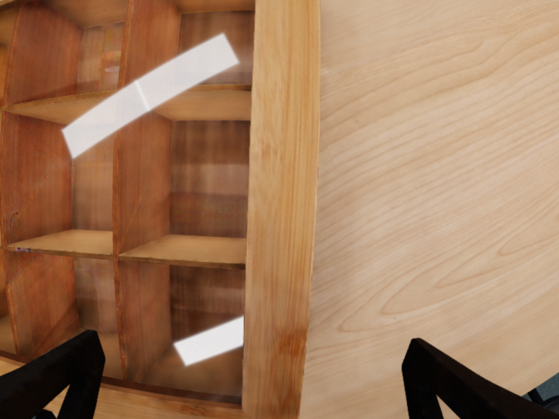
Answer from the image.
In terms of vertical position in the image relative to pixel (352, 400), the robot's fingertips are further up.
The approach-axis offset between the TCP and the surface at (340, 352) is 81 millimetres.
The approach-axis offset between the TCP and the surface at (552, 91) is 126 millimetres.
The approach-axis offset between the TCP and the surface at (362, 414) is 63 millimetres.
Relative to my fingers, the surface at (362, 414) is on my right.
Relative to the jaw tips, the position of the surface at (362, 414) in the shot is lower.
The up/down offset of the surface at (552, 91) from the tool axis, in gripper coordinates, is 93 millimetres up.
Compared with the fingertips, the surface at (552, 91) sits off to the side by 205 millimetres right.
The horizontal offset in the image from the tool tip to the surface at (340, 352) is 54 millimetres right.
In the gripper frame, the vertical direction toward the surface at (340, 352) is down.
